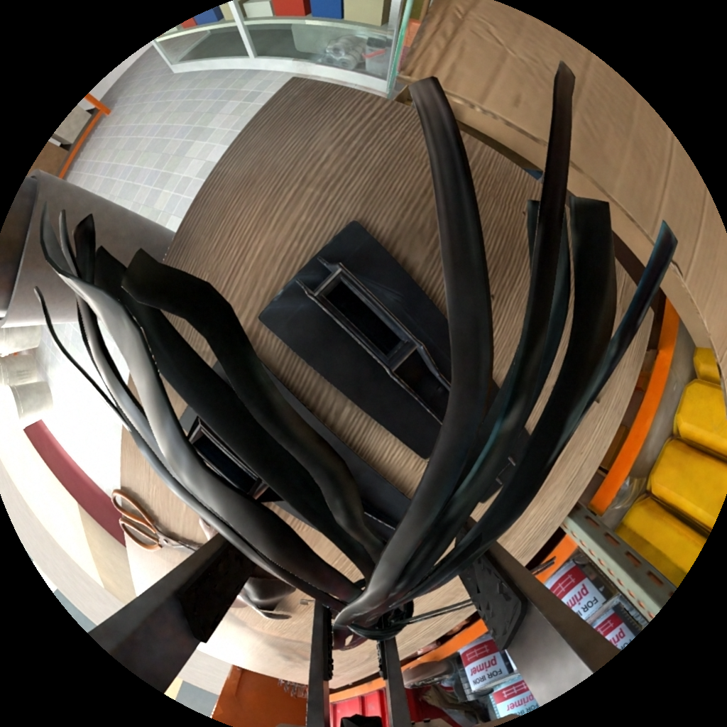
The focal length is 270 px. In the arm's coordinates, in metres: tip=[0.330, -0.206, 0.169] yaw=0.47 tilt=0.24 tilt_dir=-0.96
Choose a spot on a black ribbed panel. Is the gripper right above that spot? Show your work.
Black ribbed panel: pixel (399, 358)
Going straight down, the gripper lands at: (353, 422)
Error right in the picture ≈ 0.027 m
Error up in the picture ≈ 0.064 m
Picture right, in the arm's axes = (cos(yaw), sin(yaw)) = (cos(0.47), sin(0.47)) = (0.892, 0.453)
Picture up, in the arm's axes = (-sin(yaw), cos(yaw)) = (-0.453, 0.892)
Move = error right · picture right + error up · picture up = 0.027 · (0.892, 0.453) + 0.064 · (-0.453, 0.892) = (-0.005, 0.069) m
Target = tip + move = (0.330, -0.206) + (-0.005, 0.069) = (0.325, -0.137) m
Distance to move = √((-0.005)² + 0.069²) = 0.069 m
Lined up (within 0.02 m)? 0.069 ≥ 0.02, so no
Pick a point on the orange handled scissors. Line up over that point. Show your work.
Orange handled scissors: pixel (179, 544)
Going straight down, the gripper lands at: (353, 422)
Error right in the picture ≈ -0.241 m
Error up in the picture ≈ -0.193 m
Picture right, in the arm's axes = (cos(yaw), sin(yaw)) = (cos(0.47), sin(0.47)) = (0.892, 0.453)
Picture up, in the arm's axes = (-sin(yaw), cos(yaw)) = (-0.453, 0.892)
Move = error right · picture right + error up · picture up = -0.241 · (0.892, 0.453) + (-0.193) · (-0.453, 0.892) = (-0.128, -0.281) m
Target = tip + move = (0.330, -0.206) + (-0.128, -0.281) = (0.202, -0.487) m
Distance to move = √((-0.128)² + (-0.281)²) = 0.309 m
Lined up already (within 0.02 m)? 0.309 ≥ 0.02, so no
